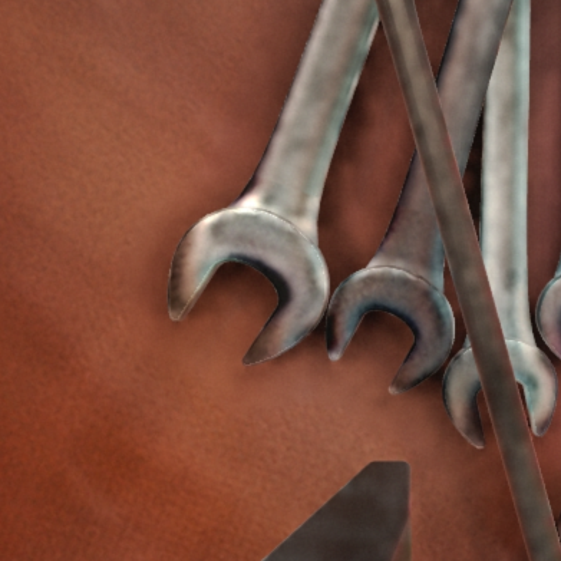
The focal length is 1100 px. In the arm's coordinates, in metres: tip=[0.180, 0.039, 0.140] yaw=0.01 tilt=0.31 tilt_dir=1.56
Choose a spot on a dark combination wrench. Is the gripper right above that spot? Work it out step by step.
Dark combination wrench: pixel (416, 302)
Where the gripper would land: (465, 394)
Gap right in the picture ≈ -0.009 m
Gap up in the picture ≈ 0.018 m
Picture right, in the arm's axes = (cos(yaw), sin(yaw)) = (cos(0.01), sin(0.01)) = (1.000, 0.010)
Picture up, in the arm's axes = (-sin(yaw), cos(yaw)) = (-0.010, 1.000)
Move = gap right × picture right + gap up × picture up = -0.009 × (1.000, 0.010) + 0.018 × (-0.010, 1.000) = (-0.009, 0.018) m
Goal = tip + move = (0.180, 0.039) + (-0.009, 0.018) = (0.171, 0.057) m
Distance to move = √((-0.009)² + 0.018²) = 0.02012 m
Lined up (within 0.02 m)? 0.02012 ≥ 0.02, so no
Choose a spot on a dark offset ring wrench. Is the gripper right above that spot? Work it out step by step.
Dark offset ring wrench: pixel (442, 184)
Where the gripper would land: (465, 394)
Gap right in the picture ≈ -0.005 m
Gap up in the picture ≈ 0.039 m
Picture right, in the arm's axes = (cos(yaw), sin(yaw)) = (cos(0.01), sin(0.01)) = (1.000, 0.010)
Picture up, in the arm's axes = (-sin(yaw), cos(yaw)) = (-0.010, 1.000)
Move = gap right × picture right + gap up × picture up = -0.005 × (1.000, 0.010) + 0.039 × (-0.010, 1.000) = (-0.005, 0.039) m
Goal = tip + move = (0.180, 0.039) + (-0.005, 0.039) = (0.175, 0.078) m
Distance to move = √((-0.005)² + 0.039²) = 0.039 m
Lined up (within 0.02 m)? 0.039 ≥ 0.02, so no
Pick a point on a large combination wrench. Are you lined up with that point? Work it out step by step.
Large combination wrench: pixel (293, 257)
Where the gripper would land: (465, 394)
Gap right in the picture ≈ -0.033 m
Gap up in the picture ≈ 0.026 m
Picture right, in the arm's axes = (cos(yaw), sin(yaw)) = (cos(0.01), sin(0.01)) = (1.000, 0.010)
Picture up, in the arm's axes = (-sin(yaw), cos(yaw)) = (-0.010, 1.000)
Move = gap right × picture right + gap up × picture up = -0.033 × (1.000, 0.010) + 0.026 × (-0.010, 1.000) = (-0.033, 0.026) m
Goal = tip + move = (0.180, 0.039) + (-0.033, 0.026) = (0.147, 0.065) m
Distance to move = √((-0.033)² + 0.026²) = 0.042 m
Lined up (within 0.02 m)? 0.042 ≥ 0.02, so no
